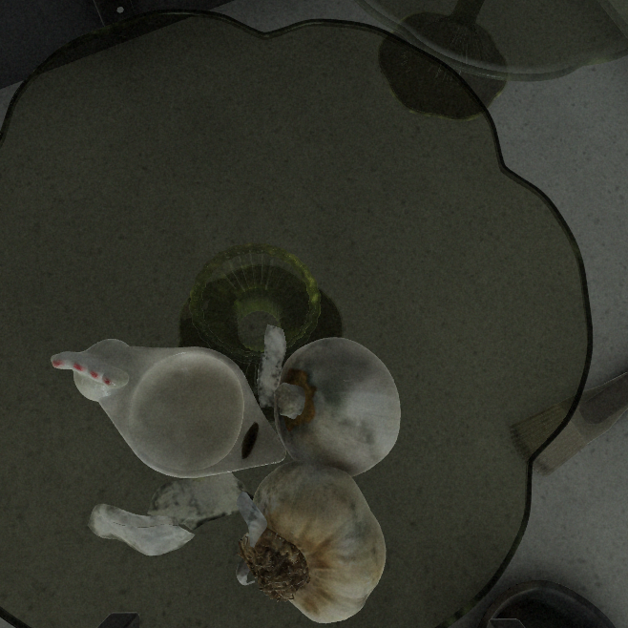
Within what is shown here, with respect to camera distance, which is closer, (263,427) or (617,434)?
(263,427)

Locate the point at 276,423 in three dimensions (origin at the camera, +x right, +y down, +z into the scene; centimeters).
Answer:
(-1.5, 4.3, 20.4)

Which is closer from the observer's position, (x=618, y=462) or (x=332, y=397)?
(x=332, y=397)

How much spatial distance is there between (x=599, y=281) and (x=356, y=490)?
286 millimetres

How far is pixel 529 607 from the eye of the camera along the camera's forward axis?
31.4cm

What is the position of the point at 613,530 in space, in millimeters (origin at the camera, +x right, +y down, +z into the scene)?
(193, 140, 332)

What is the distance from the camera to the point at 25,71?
384mm

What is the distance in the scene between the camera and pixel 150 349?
0.193 metres

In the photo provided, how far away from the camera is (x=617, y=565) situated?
1.071ft

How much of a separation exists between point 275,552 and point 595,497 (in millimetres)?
255

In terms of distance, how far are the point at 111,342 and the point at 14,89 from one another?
0.992ft

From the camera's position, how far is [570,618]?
31.2cm

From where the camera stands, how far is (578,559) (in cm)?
32.6

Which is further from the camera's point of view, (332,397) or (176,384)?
(176,384)

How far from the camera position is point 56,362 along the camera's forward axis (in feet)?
0.588

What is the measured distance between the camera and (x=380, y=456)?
192mm

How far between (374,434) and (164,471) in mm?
76
